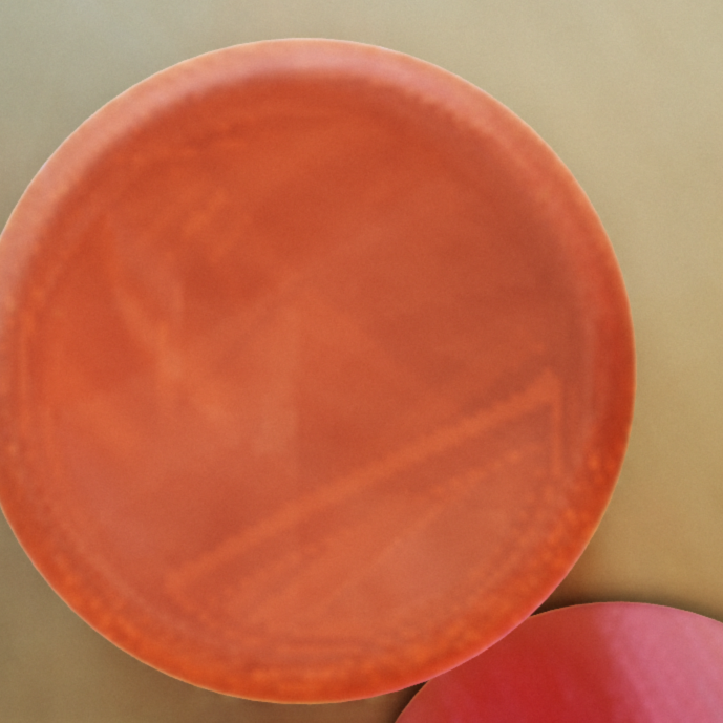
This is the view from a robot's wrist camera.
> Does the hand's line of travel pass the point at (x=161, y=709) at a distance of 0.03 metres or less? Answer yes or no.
no
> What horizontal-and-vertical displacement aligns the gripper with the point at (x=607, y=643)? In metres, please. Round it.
0.04 to the right / 0.06 down
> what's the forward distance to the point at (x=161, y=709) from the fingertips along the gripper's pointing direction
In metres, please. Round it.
0.06
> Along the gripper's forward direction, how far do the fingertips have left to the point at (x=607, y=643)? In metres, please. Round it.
0.04
